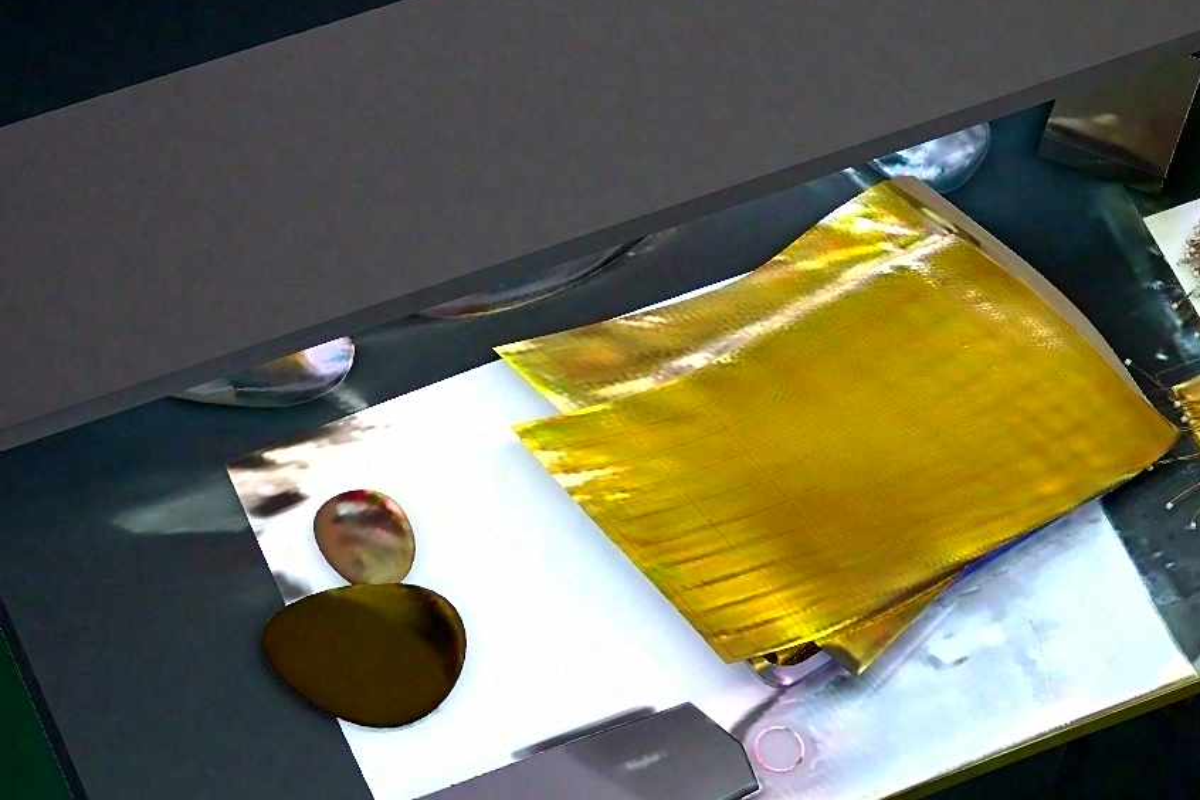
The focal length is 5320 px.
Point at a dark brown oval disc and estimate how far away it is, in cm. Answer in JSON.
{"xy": [349, 633], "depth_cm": 424.2}
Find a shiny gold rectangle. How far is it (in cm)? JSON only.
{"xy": [773, 535], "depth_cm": 429.3}
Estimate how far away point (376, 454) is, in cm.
434.9
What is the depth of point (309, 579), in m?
4.29
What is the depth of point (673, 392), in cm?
435.2
